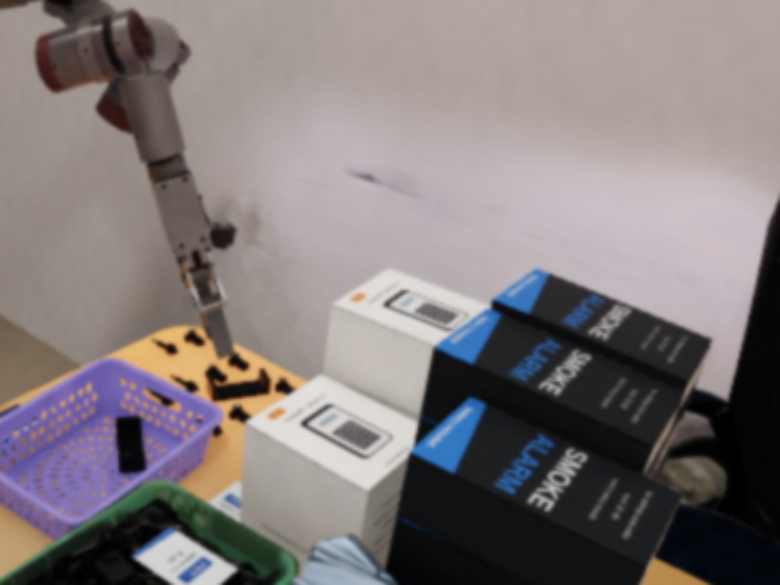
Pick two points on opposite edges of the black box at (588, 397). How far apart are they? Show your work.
Physical span ≈ 19.4 cm
Edge pixels: (431, 358), (673, 419)
Span in the image = sqrt((673 - 431)^2 + (419 - 358)^2) = 250 px
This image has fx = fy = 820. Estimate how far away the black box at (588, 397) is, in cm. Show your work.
Depth = focal length * physical span / span in the image = 820 * 19.4 / 250 = 63.6 cm
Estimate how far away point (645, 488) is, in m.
0.55
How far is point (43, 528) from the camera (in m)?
0.75
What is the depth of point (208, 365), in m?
1.03
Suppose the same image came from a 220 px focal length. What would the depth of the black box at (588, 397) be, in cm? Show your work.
Depth = focal length * physical span / span in the image = 220 * 19.4 / 250 = 17.1 cm
